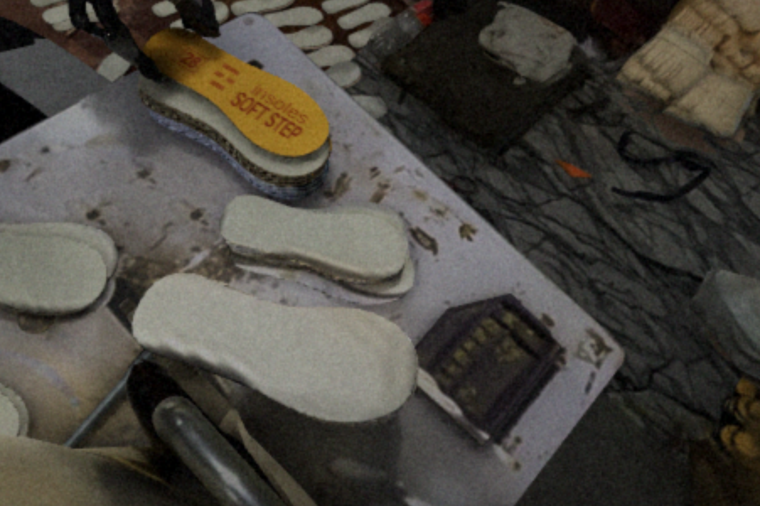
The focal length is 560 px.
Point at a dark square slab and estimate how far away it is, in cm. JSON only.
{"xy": [449, 81], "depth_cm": 154.5}
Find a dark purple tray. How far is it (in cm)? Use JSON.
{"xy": [484, 341], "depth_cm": 52.9}
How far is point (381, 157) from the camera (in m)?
0.61
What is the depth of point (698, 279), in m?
1.53
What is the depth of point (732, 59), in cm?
165.6
